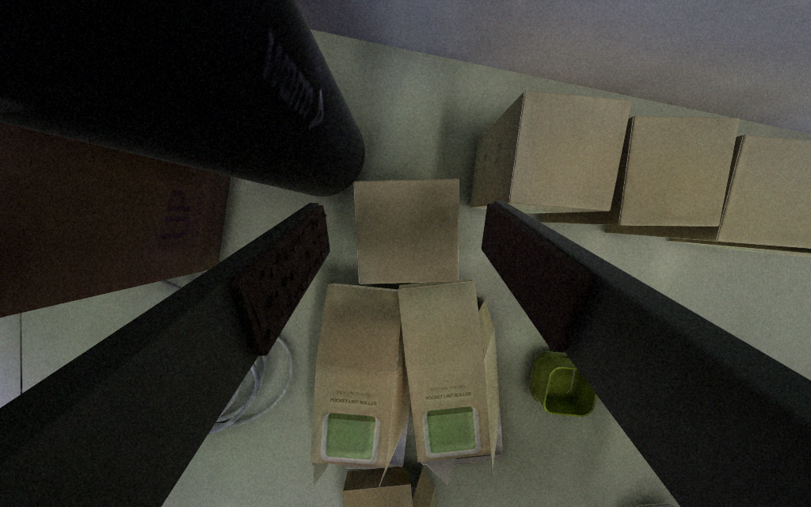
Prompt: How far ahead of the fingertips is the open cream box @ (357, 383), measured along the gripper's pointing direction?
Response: 1.0 cm

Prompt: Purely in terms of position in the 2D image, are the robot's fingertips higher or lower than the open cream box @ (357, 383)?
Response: higher

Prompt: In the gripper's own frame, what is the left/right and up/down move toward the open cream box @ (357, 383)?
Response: left: 3.0 cm, then down: 10.4 cm

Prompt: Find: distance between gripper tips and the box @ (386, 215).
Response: 2.2 cm

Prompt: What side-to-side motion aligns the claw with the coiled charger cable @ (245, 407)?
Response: left: 12.2 cm

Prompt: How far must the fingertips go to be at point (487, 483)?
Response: 25.6 cm

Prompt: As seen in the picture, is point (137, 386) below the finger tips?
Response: yes

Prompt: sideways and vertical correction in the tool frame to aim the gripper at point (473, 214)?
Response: right: 5.1 cm, then down: 2.0 cm

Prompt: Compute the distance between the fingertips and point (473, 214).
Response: 10.2 cm

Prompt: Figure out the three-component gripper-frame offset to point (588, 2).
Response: right: 8.5 cm, then up: 8.8 cm, then forward: 5.9 cm

